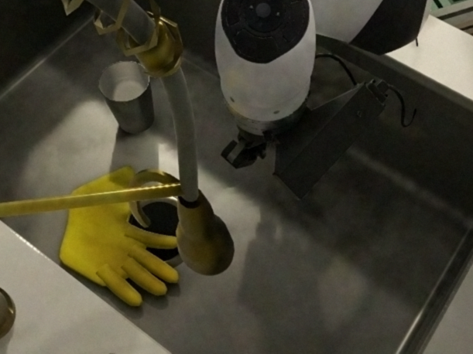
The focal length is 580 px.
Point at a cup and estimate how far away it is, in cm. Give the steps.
Position in the image: (120, 94)
Endpoints: (114, 63), (147, 129)
Apparent size = sqrt((147 - 114)^2 + (129 - 63)^2) = 74 px
Real size ≈ 10.6 cm
Distance from the camera = focal length * real size / apparent size = 580 * 10.6 / 74 = 83.1 cm
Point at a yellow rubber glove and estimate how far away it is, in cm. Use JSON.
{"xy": [87, 236], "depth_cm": 76.2}
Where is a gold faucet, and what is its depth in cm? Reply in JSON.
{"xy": [198, 239], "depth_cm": 39.1}
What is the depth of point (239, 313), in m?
0.728
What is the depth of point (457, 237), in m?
0.781
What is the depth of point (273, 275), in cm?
75.3
